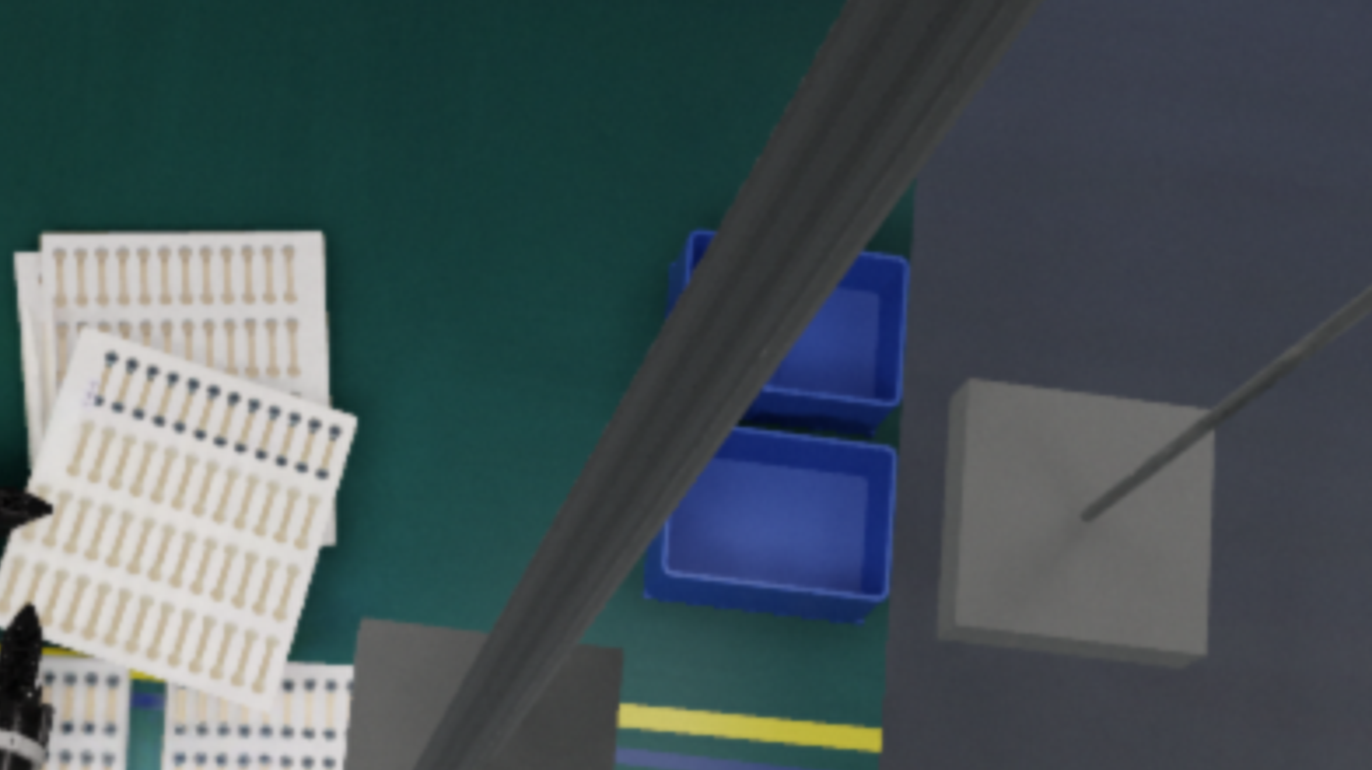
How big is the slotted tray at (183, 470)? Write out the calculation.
Real size ≈ 21.2 cm
Edges: (31, 473), (314, 563)
Apparent size = sqrt((314 - 31)^2 + (563 - 473)^2) = 297 px
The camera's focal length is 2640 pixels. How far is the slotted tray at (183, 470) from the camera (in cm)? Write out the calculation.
Distance from the camera = focal length * real size / apparent size = 2640 * 21.2 / 297 = 188.4 cm
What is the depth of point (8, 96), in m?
2.024
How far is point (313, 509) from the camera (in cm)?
193.3
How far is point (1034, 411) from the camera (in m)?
1.037
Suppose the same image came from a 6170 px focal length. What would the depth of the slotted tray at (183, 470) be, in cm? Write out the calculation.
Distance from the camera = focal length * real size / apparent size = 6170 * 21.2 / 297 = 440.4 cm
